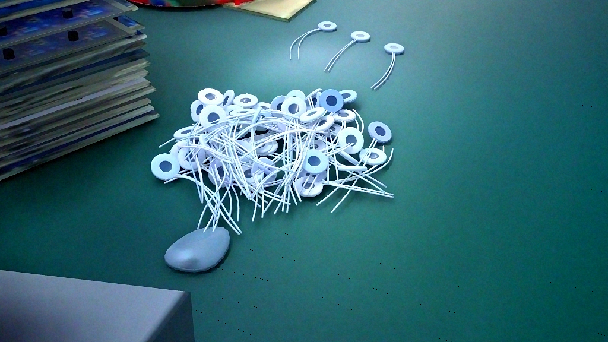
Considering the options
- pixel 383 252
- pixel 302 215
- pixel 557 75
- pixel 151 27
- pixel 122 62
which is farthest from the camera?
pixel 151 27

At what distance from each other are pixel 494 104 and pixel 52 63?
32.5cm

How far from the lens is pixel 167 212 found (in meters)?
0.371

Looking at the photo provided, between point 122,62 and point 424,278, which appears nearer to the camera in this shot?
point 424,278

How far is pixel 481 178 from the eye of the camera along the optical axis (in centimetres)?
41.4

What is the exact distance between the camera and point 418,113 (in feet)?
1.573

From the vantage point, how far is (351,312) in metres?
0.314

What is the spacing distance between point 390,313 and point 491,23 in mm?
416

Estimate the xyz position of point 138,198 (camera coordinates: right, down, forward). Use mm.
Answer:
(-101, 16, 381)

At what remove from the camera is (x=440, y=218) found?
37.8 cm

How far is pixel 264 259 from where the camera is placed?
342mm

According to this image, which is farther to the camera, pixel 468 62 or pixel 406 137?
pixel 468 62

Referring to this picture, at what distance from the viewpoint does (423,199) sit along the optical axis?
0.393 m

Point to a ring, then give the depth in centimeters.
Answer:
[306,117], 41.8 centimeters

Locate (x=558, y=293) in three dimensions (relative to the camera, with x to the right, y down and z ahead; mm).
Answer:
(135, 65, 331)

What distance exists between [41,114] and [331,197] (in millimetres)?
189

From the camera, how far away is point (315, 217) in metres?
0.374

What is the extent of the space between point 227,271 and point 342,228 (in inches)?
2.92
